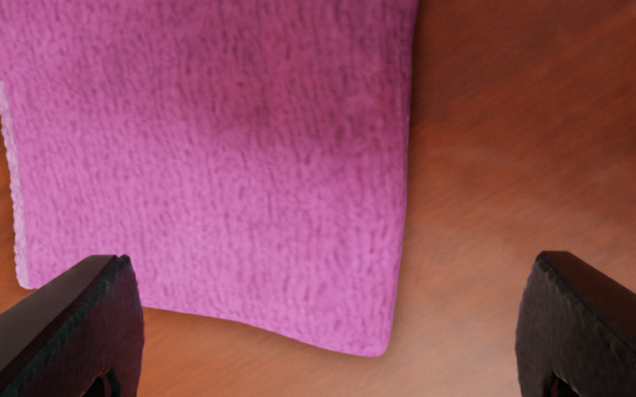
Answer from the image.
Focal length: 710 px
Distance from the end of the fingers to the spot at (x=444, y=355), please. I need it in inches. Reply in plain English. Answer: Straight-line range from the fingertips to the spot at (x=444, y=355): 4.5 in.
Do we move right or left to line up with the spot at (x=629, y=45)? Answer in a sentence. Answer: To bring the tool in line with the spot at (x=629, y=45), nudge it right.
In the approach direction, what's the distance between the fingertips and the spot at (x=629, y=45)? I need it in inches. Answer in a sentence. Answer: The approach depth from the fingertips to the spot at (x=629, y=45) is about 4.0 in.
